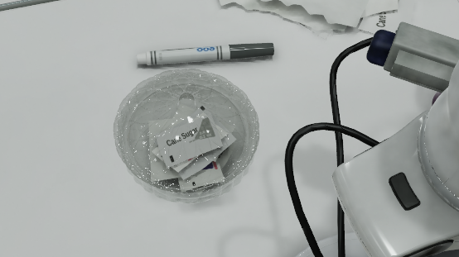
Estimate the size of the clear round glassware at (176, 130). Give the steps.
Physical size ≈ 12.5 cm
Edges: (113, 130), (259, 130)
Size in the image = 259 - 113 = 146 px
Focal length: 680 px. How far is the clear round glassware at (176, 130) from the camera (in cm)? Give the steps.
Distance from the camera = focal length × physical size / size in the image = 680 × 12.5 / 146 = 58.2 cm
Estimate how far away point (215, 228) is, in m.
0.609
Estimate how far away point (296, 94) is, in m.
0.684
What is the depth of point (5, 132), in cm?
65.3
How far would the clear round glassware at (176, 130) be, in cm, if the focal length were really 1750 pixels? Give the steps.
Distance from the camera = focal length × physical size / size in the image = 1750 × 12.5 / 146 = 149.8 cm
